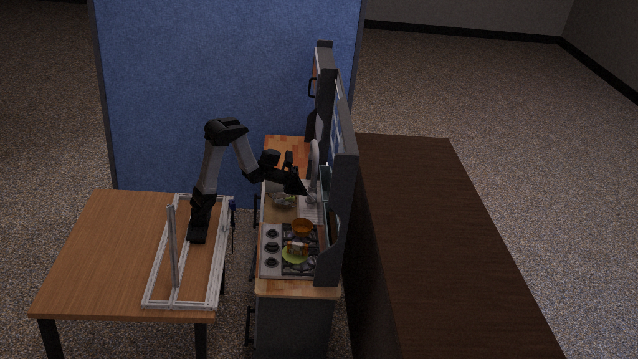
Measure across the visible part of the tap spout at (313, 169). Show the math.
Actual size: about 20.0 cm
Edges: (313, 139), (313, 188)
Apparent size = 188 - 139 = 49 px
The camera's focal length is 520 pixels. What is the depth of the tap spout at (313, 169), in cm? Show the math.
Distance = focal length * actual size / apparent size = 520 * 20.0 / 49 = 212.2 cm
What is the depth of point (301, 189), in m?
2.073
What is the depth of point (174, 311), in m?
1.620
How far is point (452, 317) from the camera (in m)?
1.516
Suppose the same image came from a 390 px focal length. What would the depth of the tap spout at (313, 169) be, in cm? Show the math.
Distance = focal length * actual size / apparent size = 390 * 20.0 / 49 = 159.2 cm
